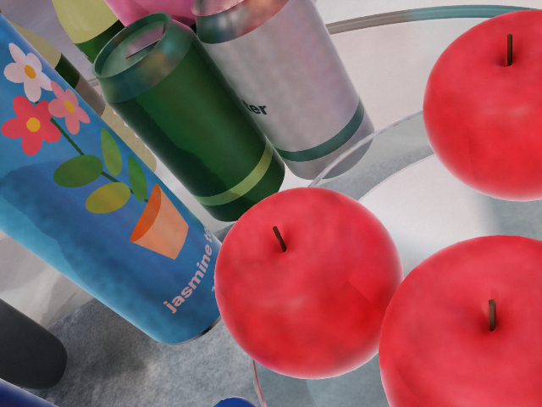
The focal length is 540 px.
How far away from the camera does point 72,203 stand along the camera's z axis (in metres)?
0.220

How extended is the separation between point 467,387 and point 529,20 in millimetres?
146

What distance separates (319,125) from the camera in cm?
28.3

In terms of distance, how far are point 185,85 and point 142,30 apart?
47mm

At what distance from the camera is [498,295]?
151mm

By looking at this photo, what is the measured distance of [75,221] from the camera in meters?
0.224

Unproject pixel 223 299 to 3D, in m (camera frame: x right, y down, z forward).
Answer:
(-0.018, 0.036, 0.204)

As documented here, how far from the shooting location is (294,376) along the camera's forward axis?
0.678ft

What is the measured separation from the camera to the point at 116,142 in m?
0.240

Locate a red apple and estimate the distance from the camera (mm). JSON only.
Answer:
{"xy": [308, 323], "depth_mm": 186}

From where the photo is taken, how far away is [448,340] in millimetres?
149

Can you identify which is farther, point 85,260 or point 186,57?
point 186,57

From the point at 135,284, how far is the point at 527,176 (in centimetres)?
17.5

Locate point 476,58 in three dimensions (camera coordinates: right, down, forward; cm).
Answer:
(8.1, -5.7, 21.3)

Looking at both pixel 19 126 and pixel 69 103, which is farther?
pixel 69 103

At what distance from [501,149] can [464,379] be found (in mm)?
95

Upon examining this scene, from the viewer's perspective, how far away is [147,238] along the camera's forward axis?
0.813ft

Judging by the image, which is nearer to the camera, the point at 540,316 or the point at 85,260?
the point at 540,316
